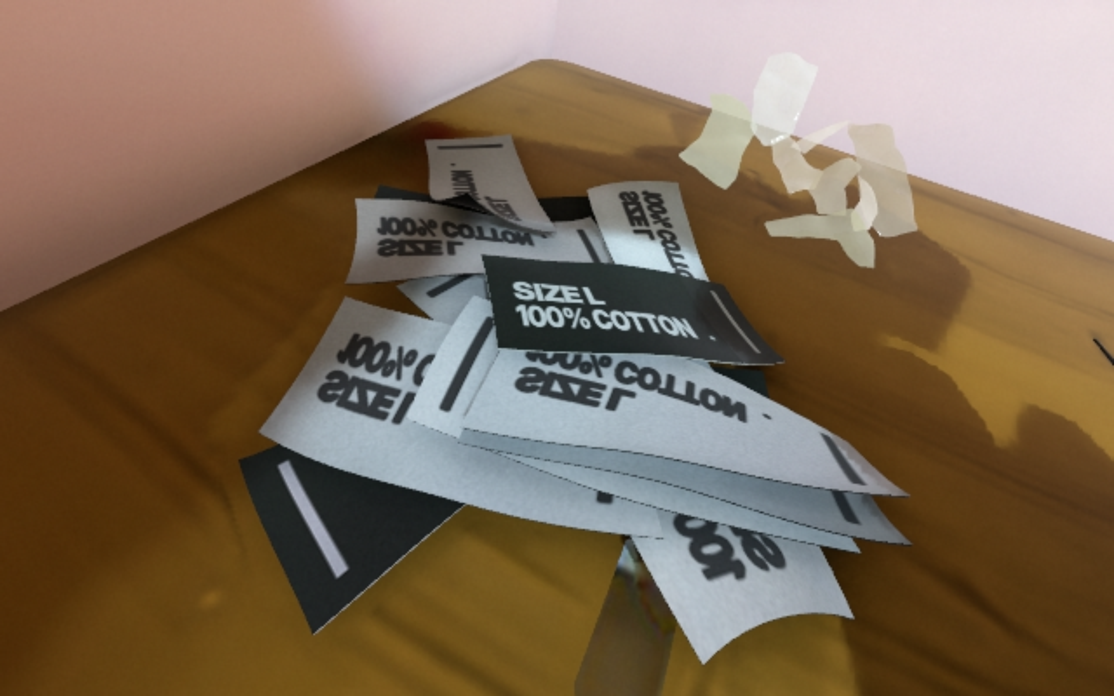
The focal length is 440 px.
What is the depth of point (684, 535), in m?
0.088
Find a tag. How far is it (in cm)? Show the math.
Location: (465, 181)
Edge pixels: (430, 190), (529, 183)
Span in the image = sqrt((529 - 430)^2 + (190 - 183)^2) = 99 px
Physical span ≈ 4.3 cm
Distance = focal length * physical span / span in the image = 440 * 4.3 / 99 = 19.1 cm
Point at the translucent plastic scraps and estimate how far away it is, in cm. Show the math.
Location: (728, 127)
Edge pixels: (723, 94), (897, 234)
Span in the image = sqrt((897 - 723)^2 + (234 - 94)^2) = 223 px
Physical span ≈ 11.5 cm
Distance = focal length * physical span / span in the image = 440 * 11.5 / 223 = 22.7 cm
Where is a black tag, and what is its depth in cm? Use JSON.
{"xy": [671, 324], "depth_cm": 12.6}
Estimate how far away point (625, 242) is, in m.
0.163
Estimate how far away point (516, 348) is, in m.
0.107
